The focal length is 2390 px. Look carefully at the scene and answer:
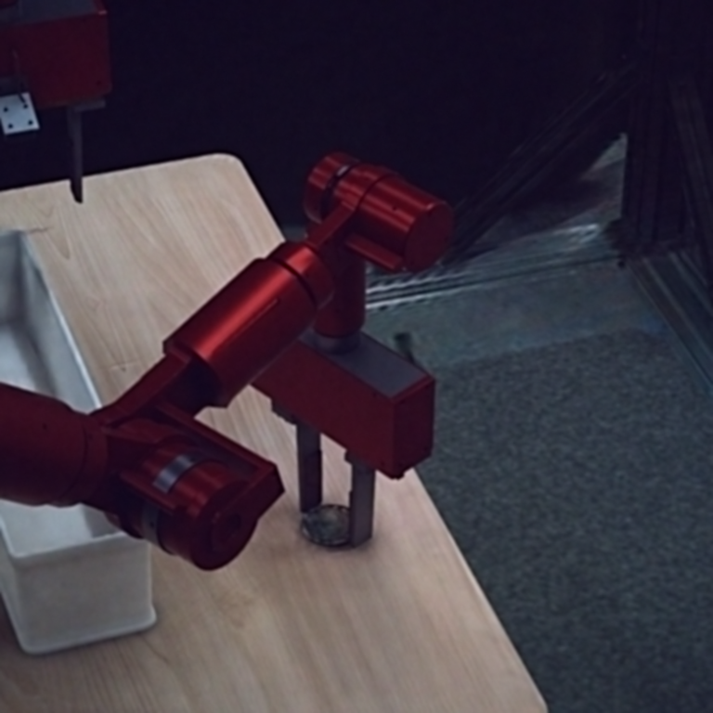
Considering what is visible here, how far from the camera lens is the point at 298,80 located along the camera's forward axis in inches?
127.33

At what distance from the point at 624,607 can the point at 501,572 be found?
0.150 metres

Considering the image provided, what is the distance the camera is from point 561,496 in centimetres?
289.1

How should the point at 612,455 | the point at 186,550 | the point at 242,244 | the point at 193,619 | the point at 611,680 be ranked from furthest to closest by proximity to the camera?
the point at 612,455 → the point at 611,680 → the point at 242,244 → the point at 193,619 → the point at 186,550

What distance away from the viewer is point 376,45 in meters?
3.208

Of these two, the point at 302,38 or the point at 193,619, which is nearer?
the point at 193,619

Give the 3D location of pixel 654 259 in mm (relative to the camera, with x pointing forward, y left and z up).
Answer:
(3256, -406, 132)

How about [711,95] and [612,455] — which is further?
[711,95]

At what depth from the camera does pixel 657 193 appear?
3253mm

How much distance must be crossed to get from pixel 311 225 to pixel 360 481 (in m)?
0.217

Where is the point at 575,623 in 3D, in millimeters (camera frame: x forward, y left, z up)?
(2714, -249, -304)

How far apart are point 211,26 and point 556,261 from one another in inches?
22.22

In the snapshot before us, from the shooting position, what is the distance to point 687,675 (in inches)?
104.33

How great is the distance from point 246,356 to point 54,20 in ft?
1.407

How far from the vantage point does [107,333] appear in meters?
2.061

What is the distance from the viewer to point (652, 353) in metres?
3.120

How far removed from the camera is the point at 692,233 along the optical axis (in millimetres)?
3299
